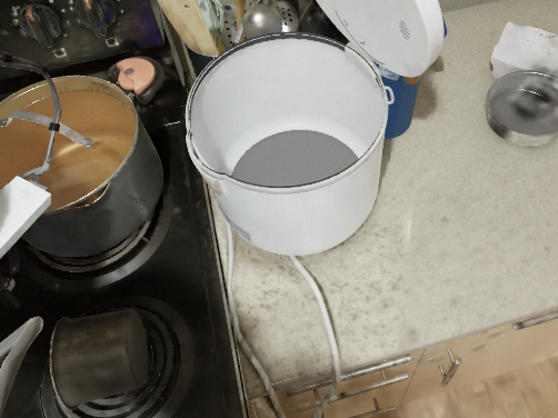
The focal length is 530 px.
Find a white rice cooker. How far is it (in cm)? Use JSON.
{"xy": [288, 123], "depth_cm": 91.4}
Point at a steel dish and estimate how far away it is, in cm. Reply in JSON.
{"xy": [527, 93], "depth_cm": 94.2}
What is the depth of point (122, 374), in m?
0.58
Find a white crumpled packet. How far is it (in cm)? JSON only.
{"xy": [515, 39], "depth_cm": 91.2}
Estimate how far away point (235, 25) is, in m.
0.87
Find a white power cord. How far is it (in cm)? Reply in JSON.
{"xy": [265, 379], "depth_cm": 69.4}
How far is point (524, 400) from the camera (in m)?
1.51
